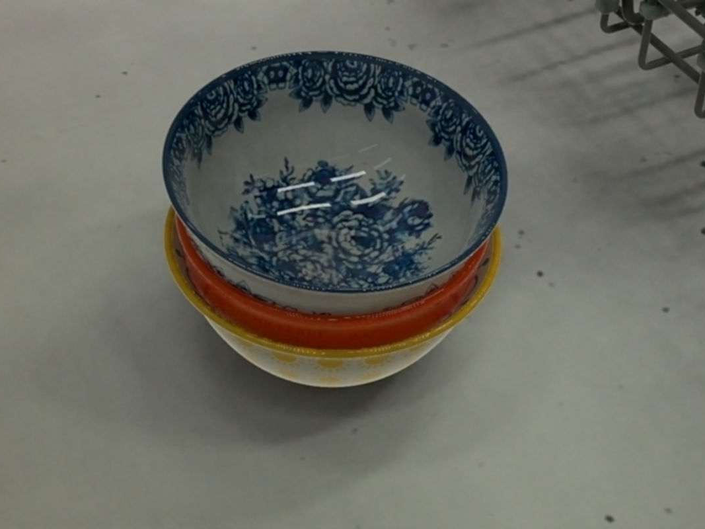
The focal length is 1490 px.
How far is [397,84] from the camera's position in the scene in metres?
0.56

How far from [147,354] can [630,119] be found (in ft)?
0.83

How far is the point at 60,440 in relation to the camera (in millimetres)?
542

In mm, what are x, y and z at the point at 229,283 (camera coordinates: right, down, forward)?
(-41, 6, 502)

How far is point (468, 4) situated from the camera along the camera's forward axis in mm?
740

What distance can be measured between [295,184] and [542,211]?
0.404 ft

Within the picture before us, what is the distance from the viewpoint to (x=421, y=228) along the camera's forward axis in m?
0.56

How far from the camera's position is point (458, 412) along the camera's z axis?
556 mm

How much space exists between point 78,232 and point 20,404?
9.3 centimetres

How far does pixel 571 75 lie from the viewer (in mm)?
702

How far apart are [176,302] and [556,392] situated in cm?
15.3

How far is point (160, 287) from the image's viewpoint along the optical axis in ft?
1.96

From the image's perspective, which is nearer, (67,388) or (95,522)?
(95,522)

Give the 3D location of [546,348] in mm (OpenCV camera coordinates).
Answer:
(76, 33, 580)

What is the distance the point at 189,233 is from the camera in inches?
19.97

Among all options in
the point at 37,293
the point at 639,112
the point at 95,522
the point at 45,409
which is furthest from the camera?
the point at 639,112

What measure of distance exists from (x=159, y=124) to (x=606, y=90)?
0.682 feet

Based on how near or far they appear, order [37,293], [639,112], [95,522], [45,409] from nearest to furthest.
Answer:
[95,522], [45,409], [37,293], [639,112]

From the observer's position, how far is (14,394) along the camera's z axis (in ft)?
1.82

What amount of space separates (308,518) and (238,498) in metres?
0.03

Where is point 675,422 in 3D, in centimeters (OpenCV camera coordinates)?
(12.1, 5.9, 55.6)

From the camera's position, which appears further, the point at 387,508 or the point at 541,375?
the point at 541,375

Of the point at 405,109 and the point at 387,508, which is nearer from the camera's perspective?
the point at 387,508
